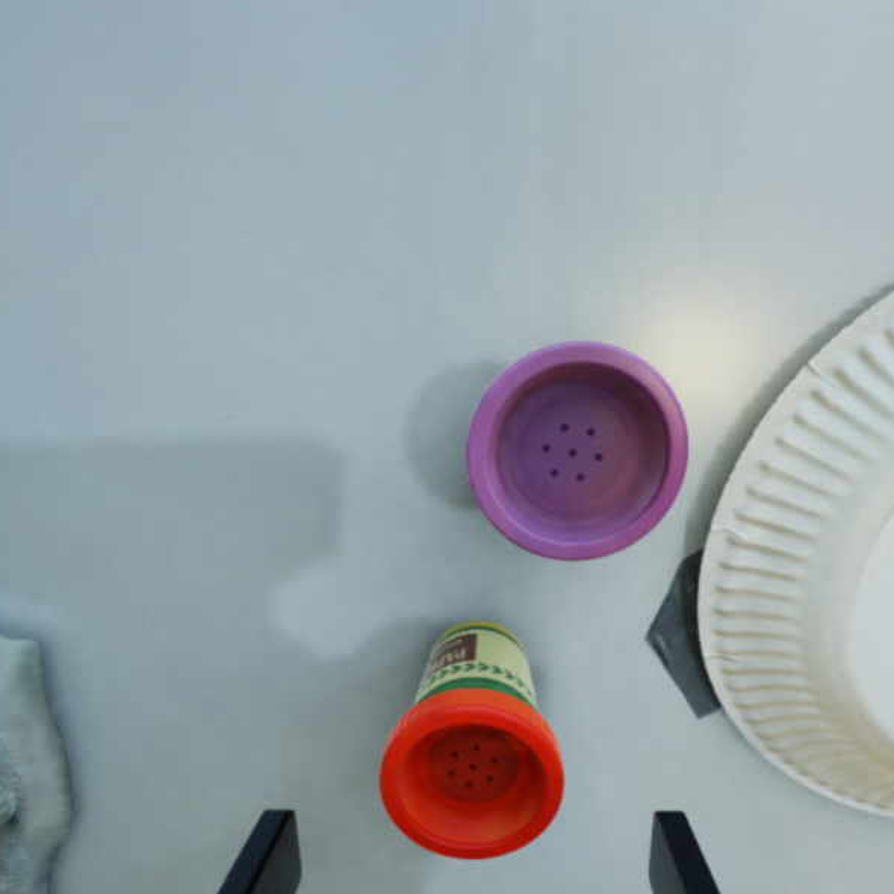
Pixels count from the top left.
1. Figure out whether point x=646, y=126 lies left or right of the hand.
right
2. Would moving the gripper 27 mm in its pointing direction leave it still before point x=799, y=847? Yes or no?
Yes.
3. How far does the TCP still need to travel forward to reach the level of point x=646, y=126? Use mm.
55
